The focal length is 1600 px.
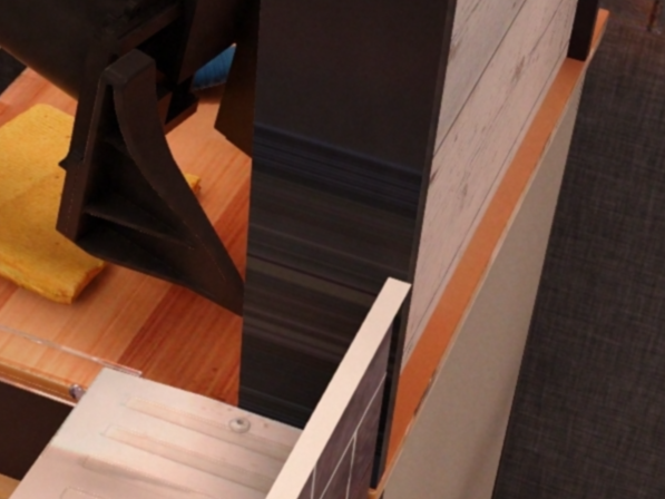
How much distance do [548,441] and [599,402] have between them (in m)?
0.063

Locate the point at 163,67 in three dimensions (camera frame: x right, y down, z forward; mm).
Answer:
(-72, -77, 683)

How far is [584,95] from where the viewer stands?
3.317ft

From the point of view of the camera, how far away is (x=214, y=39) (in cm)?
68.7

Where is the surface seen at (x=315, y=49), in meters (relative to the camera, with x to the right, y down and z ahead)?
(-0.005, -0.065, 0.525)

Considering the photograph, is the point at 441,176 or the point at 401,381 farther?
the point at 401,381

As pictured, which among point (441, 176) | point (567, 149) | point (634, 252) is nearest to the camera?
point (441, 176)

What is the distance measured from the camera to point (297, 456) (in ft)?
1.659

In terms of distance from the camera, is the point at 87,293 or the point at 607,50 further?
the point at 607,50

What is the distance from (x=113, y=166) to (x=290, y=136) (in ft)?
0.431

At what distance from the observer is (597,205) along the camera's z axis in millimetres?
1059

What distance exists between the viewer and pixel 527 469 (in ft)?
4.051

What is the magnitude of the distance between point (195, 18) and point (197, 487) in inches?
7.49

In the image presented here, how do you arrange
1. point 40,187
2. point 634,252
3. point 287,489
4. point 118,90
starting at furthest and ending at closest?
point 634,252, point 40,187, point 118,90, point 287,489

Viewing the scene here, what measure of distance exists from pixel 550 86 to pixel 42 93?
0.272m

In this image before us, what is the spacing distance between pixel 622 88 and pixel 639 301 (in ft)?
0.555

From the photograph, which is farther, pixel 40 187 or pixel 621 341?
pixel 621 341

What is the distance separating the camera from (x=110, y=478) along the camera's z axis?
0.613 metres

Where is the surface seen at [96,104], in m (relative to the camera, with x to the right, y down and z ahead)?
(-0.091, -0.056, 0.616)

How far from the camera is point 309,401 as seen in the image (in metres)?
0.629

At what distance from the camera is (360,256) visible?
1.879ft

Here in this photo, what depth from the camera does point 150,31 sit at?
643 mm

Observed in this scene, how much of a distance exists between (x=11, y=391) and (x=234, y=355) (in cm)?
9.9
